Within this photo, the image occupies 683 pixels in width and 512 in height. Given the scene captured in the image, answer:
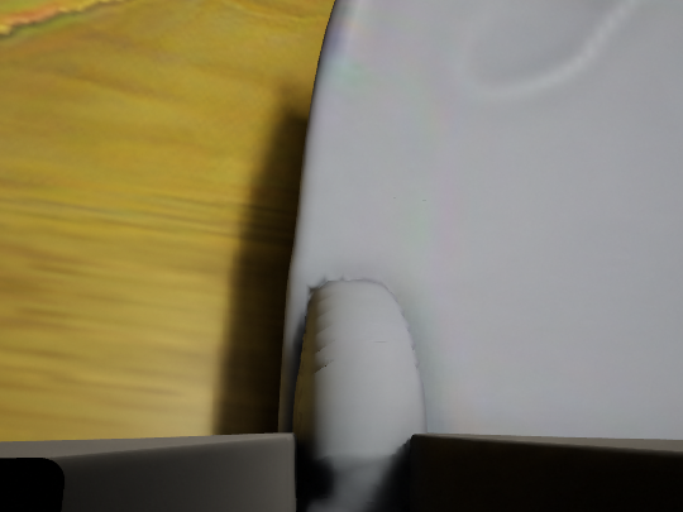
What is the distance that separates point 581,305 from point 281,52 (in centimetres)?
6.8

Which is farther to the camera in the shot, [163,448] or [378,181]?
[378,181]

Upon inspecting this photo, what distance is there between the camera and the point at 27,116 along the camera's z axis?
111mm

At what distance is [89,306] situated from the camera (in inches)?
3.94

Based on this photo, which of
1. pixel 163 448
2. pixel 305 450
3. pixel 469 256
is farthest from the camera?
pixel 469 256

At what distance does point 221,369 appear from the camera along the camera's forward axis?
0.100 meters

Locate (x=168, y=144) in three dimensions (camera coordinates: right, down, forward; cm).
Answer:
(-2.5, -1.6, 11.5)

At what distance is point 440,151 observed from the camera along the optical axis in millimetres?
88

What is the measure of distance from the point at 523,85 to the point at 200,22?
5.8 cm

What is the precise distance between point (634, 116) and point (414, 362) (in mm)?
49

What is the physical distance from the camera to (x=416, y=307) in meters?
0.079

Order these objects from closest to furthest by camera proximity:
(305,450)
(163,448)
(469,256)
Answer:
(163,448)
(305,450)
(469,256)

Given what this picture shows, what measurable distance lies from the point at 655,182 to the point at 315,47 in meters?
0.061

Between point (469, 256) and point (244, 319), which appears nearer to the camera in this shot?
point (469, 256)

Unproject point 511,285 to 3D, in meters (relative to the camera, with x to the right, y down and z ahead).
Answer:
(0.017, 0.003, 0.083)

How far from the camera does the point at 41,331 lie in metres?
0.097

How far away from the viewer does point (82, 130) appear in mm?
112

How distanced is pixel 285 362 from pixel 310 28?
0.075 meters

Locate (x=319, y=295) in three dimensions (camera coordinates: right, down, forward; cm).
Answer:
(-0.2, 0.3, 7.2)

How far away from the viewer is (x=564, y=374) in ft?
0.268

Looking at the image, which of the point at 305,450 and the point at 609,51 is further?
the point at 609,51

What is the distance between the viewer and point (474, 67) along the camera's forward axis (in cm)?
9.4
